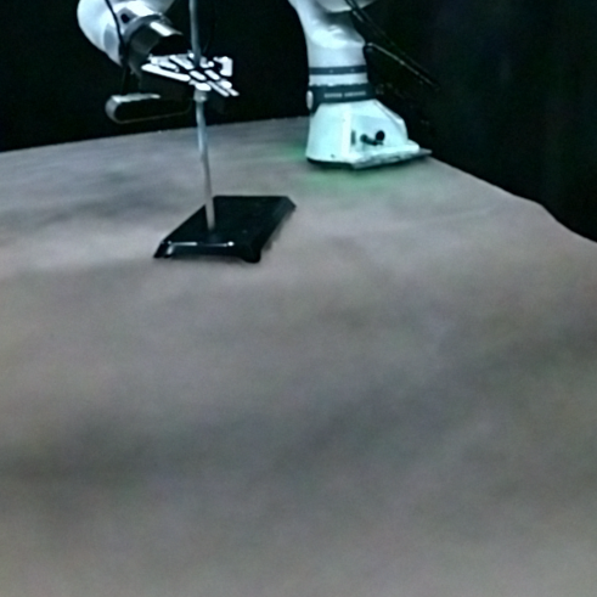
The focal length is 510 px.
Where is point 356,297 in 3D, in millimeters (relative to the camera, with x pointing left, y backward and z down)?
(-57, -497, -1)

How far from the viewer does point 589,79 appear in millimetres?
498

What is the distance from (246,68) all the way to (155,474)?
146.0 centimetres

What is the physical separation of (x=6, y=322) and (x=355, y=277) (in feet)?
1.22

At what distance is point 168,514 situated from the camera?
0.28m

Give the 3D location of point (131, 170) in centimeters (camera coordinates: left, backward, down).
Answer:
(36.6, -104.5, -26.5)

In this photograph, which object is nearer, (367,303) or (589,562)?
(589,562)

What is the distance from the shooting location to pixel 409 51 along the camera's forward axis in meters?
0.98

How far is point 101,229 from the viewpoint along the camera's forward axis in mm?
718

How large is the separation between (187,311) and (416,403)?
24.3 cm

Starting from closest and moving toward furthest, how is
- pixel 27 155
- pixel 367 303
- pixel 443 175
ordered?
pixel 367 303, pixel 443 175, pixel 27 155

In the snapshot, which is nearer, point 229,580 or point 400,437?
point 229,580

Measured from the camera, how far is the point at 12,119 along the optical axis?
54.93 inches

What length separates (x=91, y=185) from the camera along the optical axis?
0.95m

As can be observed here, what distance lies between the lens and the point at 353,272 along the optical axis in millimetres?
545

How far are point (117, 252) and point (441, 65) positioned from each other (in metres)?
0.67

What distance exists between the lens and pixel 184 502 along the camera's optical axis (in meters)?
0.29
